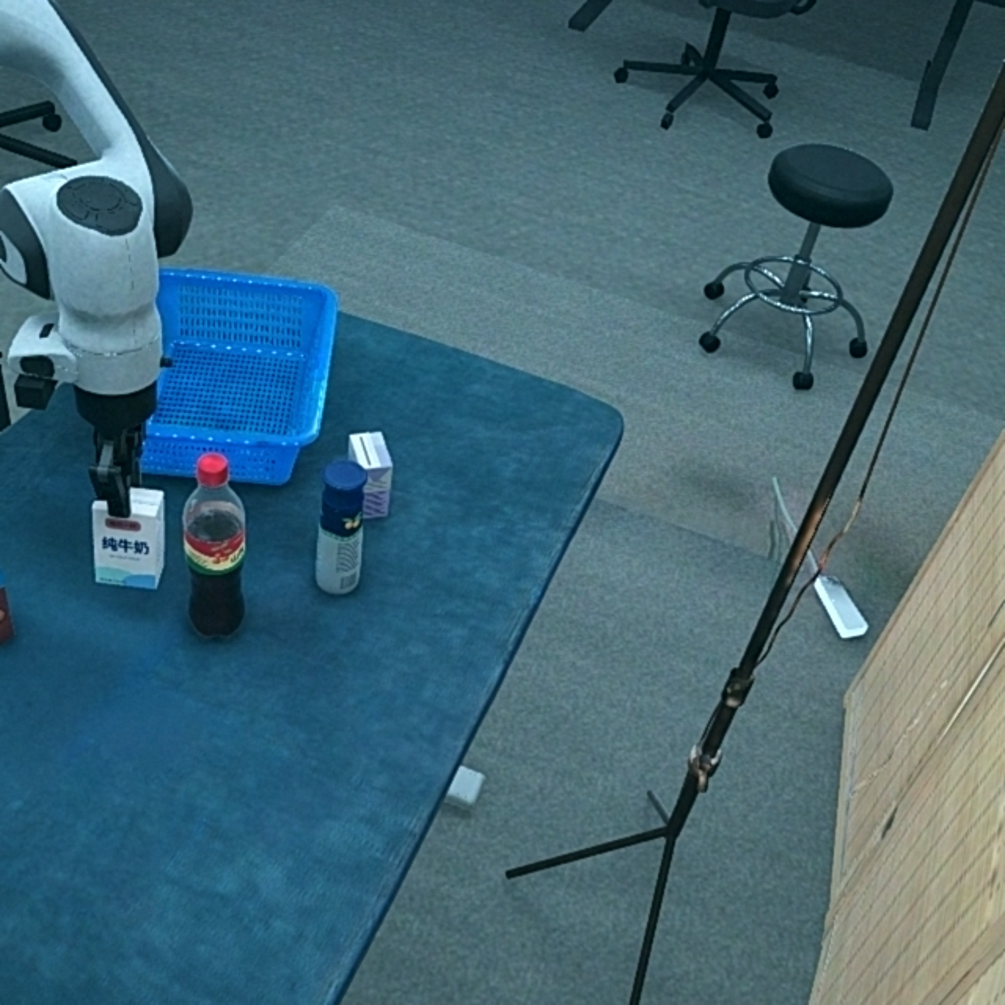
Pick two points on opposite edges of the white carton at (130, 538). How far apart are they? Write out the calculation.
Physical size ≈ 6.8 cm
Opposite edges: (94, 538), (162, 538)
Apparent size = 162 − 94 = 68 px
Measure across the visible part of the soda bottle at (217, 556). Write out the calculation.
Physical size ≈ 6.1 cm
Opposite edges: (185, 557), (244, 556)
Apparent size = √((244 − 185)² + (557 − 556)²) = 59 px
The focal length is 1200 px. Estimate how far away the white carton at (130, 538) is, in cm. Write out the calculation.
Distance = focal length × physical size ÷ apparent size = 1200 × 6.8 ÷ 68 = 120.0 cm
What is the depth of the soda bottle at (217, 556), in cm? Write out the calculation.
Distance = focal length × physical size ÷ apparent size = 1200 × 6.1 ÷ 59 = 124.1 cm
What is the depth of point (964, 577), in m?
1.886
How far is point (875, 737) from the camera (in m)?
2.120
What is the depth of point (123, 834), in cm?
114.9
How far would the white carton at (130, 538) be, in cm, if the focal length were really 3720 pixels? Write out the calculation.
Distance = focal length × physical size ÷ apparent size = 3720 × 6.8 ÷ 68 = 372.0 cm
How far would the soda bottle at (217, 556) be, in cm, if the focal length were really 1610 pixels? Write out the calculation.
Distance = focal length × physical size ÷ apparent size = 1610 × 6.1 ÷ 59 = 166.5 cm
